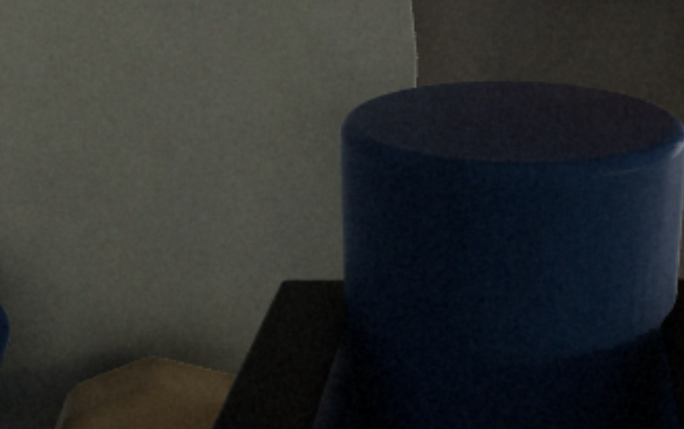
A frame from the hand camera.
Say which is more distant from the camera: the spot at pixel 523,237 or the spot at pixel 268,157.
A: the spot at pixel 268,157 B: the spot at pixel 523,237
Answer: A
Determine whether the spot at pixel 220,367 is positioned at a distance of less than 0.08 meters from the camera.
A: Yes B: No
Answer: B
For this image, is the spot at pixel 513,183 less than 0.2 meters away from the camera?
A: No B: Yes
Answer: B
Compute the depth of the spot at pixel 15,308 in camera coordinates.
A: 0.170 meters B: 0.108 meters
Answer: A
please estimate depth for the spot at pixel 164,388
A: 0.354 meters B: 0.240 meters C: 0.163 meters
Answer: C
